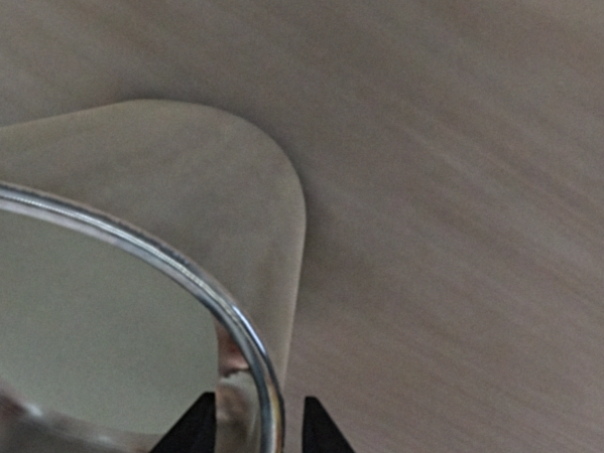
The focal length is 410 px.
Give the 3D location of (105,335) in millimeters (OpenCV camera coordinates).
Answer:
(-67, 37, 130)

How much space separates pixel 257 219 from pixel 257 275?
0.023m

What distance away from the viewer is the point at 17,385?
0.496 feet

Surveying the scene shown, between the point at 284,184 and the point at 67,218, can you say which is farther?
the point at 284,184

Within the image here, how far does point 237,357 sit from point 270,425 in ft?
0.134

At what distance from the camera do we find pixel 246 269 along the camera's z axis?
0.095 meters

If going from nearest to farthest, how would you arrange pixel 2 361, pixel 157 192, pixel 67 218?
pixel 67 218
pixel 157 192
pixel 2 361

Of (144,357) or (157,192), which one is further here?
(144,357)

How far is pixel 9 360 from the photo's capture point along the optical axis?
0.144 meters

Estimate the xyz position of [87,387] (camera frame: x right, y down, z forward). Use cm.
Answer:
(-8.2, 6.1, 14.5)

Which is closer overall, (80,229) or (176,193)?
(80,229)

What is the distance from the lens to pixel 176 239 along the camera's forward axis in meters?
0.081

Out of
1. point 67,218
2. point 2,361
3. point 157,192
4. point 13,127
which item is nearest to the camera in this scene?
point 67,218

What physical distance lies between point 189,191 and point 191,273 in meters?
0.034

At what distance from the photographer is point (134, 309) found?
123mm

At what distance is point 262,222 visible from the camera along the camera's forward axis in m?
0.119

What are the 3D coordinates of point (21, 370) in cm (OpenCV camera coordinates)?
(-11.0, 5.6, 14.6)

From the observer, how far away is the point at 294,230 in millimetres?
156

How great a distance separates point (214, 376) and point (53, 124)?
9.6 cm

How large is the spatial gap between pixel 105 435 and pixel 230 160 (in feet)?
0.411

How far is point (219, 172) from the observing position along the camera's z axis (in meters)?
0.119

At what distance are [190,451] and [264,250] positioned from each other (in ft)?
0.177

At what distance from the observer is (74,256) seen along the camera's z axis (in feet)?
0.381
